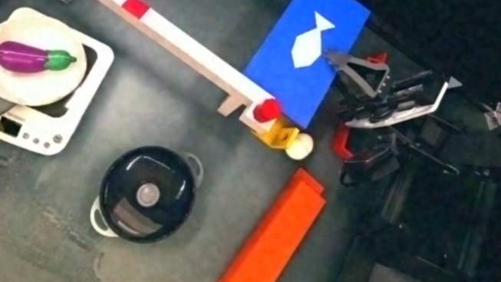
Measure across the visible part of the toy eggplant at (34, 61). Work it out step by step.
Real size ≈ 3.4 cm
Edge pixels: (32, 73), (37, 47)
Size in pixels = √((37 - 32)² + (73 - 47)²) = 26 px
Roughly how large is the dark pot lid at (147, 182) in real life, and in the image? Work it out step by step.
Real size ≈ 11.8 cm
Edge pixels: (147, 146), (147, 243)
Size in pixels = 243 - 146 = 97 px
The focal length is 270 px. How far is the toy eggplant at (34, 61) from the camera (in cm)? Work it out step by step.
Distance = focal length × real size / size in pixels = 270 × 3.4 / 26 = 35.3 cm
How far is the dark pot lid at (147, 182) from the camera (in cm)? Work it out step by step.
Distance = focal length × real size / size in pixels = 270 × 11.8 / 97 = 32.8 cm
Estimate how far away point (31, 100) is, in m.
0.35
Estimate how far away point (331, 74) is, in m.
0.35
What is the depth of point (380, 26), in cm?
52.2
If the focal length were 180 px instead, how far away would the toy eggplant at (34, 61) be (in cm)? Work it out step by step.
Distance = focal length × real size / size in pixels = 180 × 3.4 / 26 = 23.5 cm
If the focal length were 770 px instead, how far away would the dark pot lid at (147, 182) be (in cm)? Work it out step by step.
Distance = focal length × real size / size in pixels = 770 × 11.8 / 97 = 93.7 cm
